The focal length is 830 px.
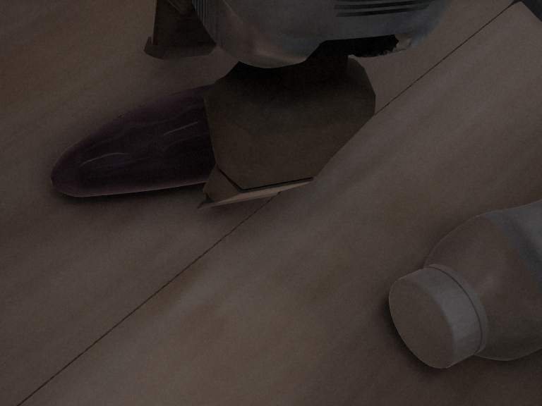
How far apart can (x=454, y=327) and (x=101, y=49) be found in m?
0.195

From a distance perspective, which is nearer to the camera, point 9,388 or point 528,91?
point 9,388

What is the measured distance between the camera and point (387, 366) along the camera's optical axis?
350 millimetres

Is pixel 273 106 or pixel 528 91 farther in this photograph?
pixel 528 91

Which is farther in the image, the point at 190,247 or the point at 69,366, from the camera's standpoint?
the point at 190,247

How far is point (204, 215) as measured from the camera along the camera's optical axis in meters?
0.352

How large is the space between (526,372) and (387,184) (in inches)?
4.13

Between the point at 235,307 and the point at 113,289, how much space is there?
5.0cm

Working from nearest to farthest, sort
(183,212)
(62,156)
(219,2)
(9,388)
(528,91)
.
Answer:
1. (219,2)
2. (9,388)
3. (62,156)
4. (183,212)
5. (528,91)

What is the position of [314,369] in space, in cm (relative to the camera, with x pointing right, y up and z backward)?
(1.8, -6.8, -33.9)

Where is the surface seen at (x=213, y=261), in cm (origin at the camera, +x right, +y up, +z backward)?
(-2.4, -2.4, -34.5)

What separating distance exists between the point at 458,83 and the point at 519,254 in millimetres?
132

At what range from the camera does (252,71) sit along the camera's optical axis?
0.826 ft

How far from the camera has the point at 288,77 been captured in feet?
0.803

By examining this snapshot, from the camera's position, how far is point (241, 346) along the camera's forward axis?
333 mm

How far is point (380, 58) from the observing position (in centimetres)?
42.0

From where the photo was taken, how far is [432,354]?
13.03 inches

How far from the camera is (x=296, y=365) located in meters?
0.337

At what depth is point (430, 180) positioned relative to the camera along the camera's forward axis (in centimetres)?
39.8

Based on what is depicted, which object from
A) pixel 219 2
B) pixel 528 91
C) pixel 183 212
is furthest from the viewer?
pixel 528 91

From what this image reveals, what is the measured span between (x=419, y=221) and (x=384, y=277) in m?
0.036

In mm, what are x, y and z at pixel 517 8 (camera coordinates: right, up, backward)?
(139, 110, -468)
